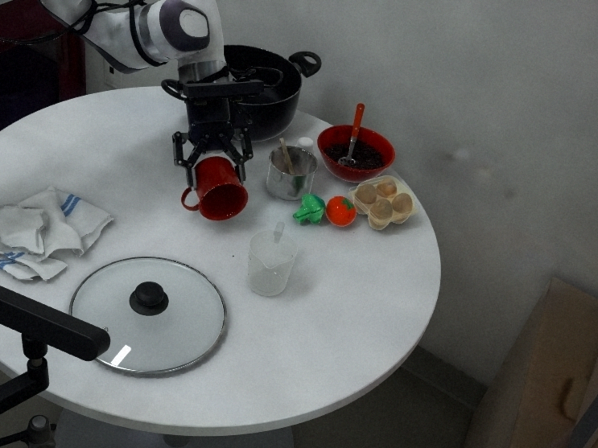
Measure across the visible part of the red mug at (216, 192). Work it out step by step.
True size ≈ 11.1 cm
Edges: (206, 217), (230, 162)
Size in the image = √((230 − 206)² + (217 − 162)²) = 60 px
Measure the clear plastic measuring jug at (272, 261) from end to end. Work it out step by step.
True size ≈ 11.1 cm
Edges: (270, 295), (274, 230)
Size in the image = √((274 − 270)² + (295 − 230)²) = 65 px
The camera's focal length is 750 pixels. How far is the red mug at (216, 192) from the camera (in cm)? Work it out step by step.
Depth = focal length × true size / size in the image = 750 × 11.1 / 60 = 138.8 cm
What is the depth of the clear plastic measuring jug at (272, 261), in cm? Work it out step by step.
Depth = focal length × true size / size in the image = 750 × 11.1 / 65 = 128.1 cm
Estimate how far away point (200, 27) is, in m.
1.25
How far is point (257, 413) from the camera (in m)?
1.10
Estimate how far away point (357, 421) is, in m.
2.03
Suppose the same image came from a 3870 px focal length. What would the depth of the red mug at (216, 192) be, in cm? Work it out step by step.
Depth = focal length × true size / size in the image = 3870 × 11.1 / 60 = 716.0 cm
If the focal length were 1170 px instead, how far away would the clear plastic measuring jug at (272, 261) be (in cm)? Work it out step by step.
Depth = focal length × true size / size in the image = 1170 × 11.1 / 65 = 199.8 cm
